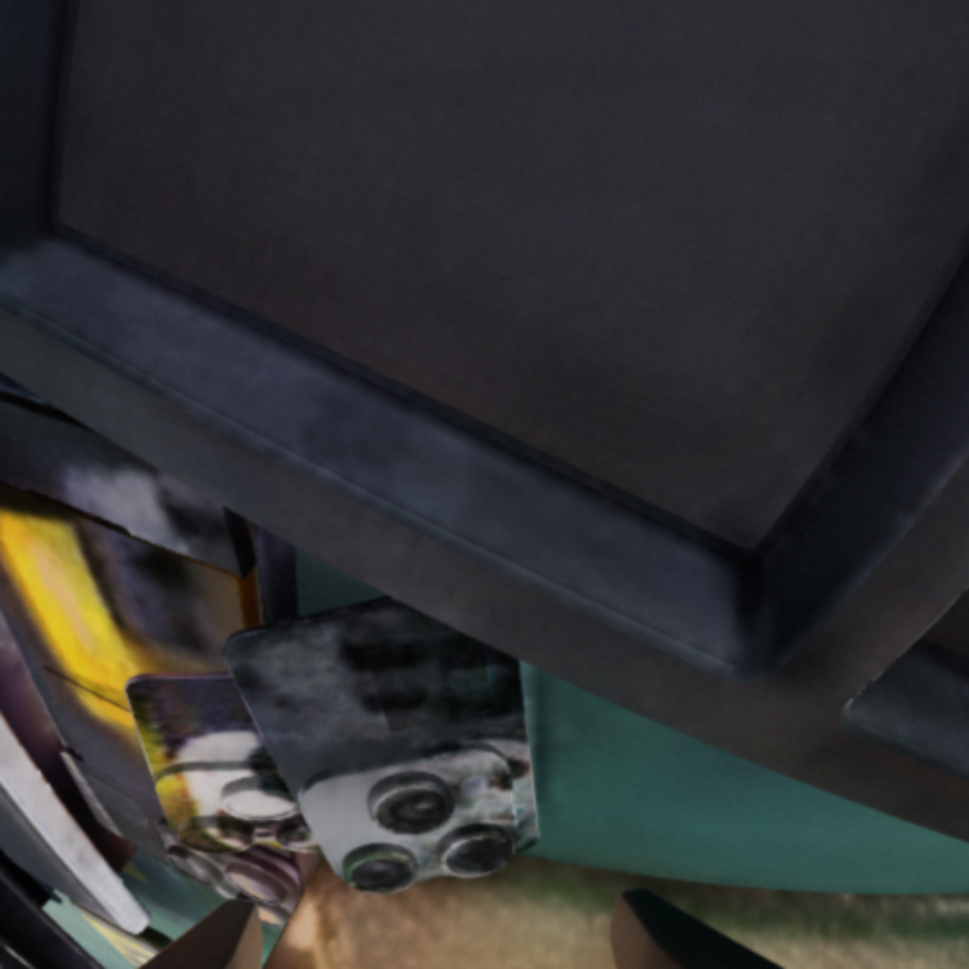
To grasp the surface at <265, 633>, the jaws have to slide left.
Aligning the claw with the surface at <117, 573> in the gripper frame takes 4.9 centimetres to the left and 4.2 centimetres up.
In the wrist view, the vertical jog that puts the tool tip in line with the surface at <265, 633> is 4.0 centimetres up.
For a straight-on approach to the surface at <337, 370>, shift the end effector 1.2 centimetres to the left and 7.5 centimetres up.
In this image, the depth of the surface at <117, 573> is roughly 10.7 centimetres.
